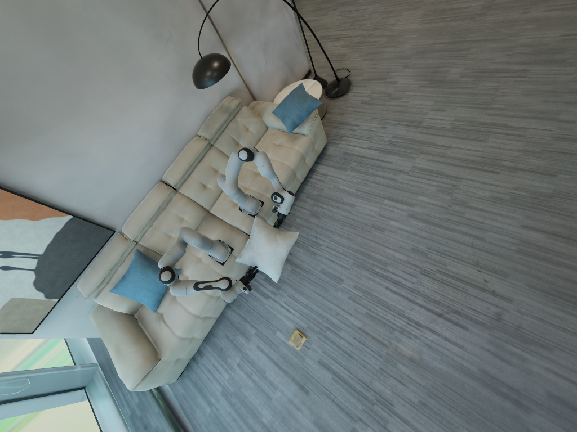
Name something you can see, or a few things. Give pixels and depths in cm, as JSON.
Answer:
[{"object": "blue cushion", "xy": [293, 103], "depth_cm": 217.7}, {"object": "black floor lamp", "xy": [216, 67], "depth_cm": 183.8}, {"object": "white cushion", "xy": [263, 255], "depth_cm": 173.3}]

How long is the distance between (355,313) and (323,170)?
151.7 centimetres

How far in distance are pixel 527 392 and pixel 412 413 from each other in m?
0.65

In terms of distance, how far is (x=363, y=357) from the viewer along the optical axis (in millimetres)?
1623

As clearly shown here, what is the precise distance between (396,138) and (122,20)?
2.57 m

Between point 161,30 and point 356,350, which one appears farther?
point 161,30

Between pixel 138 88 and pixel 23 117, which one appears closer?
pixel 23 117

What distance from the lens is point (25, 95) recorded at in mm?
1418

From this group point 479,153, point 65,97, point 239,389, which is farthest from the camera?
point 479,153

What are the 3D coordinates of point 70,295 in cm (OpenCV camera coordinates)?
(-196.5, 71.7, 198.8)

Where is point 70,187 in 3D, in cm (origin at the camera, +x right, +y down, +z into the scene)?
(-171.6, -22.8, 173.7)

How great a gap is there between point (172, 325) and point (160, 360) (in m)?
0.26

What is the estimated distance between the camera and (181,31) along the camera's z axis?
1.95m

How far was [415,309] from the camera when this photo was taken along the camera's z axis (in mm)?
1638

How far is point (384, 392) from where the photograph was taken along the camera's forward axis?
149.4 centimetres

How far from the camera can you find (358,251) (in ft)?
6.47

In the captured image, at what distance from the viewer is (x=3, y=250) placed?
5.114ft

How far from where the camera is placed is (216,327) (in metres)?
2.15
